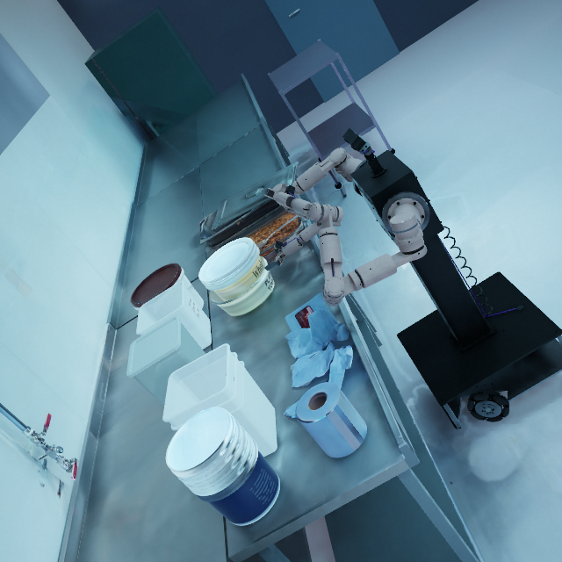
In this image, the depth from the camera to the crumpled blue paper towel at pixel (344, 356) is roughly 2.19 meters.
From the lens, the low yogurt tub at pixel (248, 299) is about 2.84 meters away.
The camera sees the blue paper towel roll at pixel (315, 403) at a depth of 1.94 meters.
